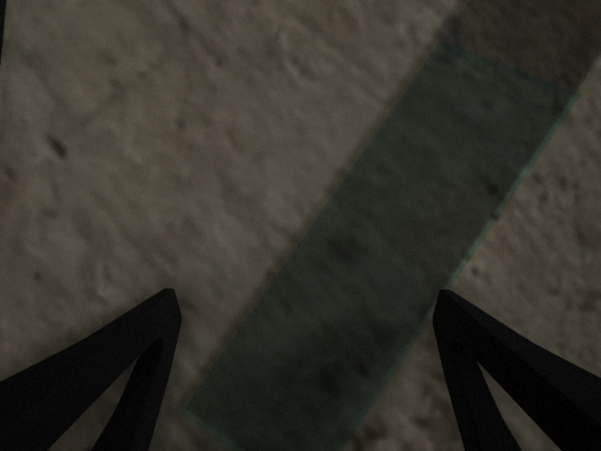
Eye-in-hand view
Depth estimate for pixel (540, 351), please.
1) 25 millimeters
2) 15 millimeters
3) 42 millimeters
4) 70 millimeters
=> 4
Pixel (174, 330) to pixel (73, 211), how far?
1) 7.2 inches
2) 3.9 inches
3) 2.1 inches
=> 3
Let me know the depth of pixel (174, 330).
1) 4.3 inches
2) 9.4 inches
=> 1
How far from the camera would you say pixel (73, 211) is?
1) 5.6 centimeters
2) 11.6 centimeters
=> 2
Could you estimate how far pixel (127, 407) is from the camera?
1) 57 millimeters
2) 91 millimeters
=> 2
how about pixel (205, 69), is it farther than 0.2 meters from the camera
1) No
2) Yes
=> 1
